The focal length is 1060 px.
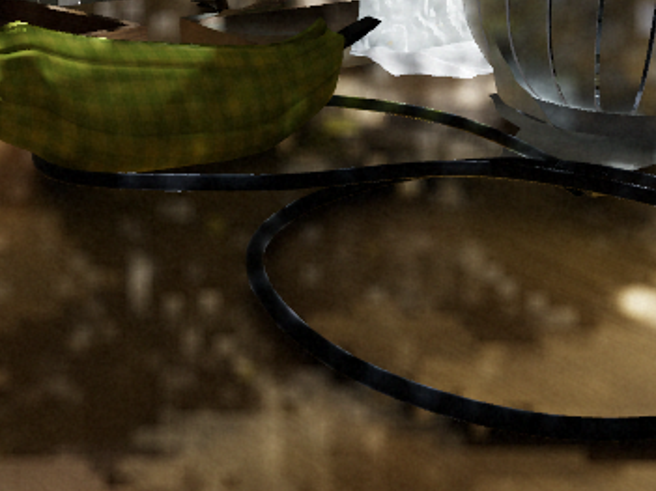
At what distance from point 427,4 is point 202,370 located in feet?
1.67

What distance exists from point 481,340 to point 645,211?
168mm

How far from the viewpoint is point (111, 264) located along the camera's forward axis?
0.45m

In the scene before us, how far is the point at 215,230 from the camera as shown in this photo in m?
0.48

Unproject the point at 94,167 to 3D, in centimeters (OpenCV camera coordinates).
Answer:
(-11.6, -3.9, 53.6)

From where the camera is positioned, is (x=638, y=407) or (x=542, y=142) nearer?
(x=638, y=407)

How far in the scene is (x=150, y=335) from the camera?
39.1 cm

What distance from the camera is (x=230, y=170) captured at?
56.1 centimetres

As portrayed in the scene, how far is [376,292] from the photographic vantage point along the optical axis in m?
0.43

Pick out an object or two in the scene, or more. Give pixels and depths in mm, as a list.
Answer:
- yellow-green banana (197, 88): 552 mm

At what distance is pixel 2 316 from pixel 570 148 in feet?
1.08

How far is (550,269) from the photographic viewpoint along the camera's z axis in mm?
449

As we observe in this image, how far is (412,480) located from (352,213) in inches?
8.47

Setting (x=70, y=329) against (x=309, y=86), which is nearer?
(x=70, y=329)

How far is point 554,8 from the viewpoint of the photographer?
0.57m

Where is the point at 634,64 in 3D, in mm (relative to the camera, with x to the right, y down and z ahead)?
(165, -98, 568)

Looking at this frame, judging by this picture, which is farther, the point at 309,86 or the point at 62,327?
the point at 309,86

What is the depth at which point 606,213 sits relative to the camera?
0.51 meters
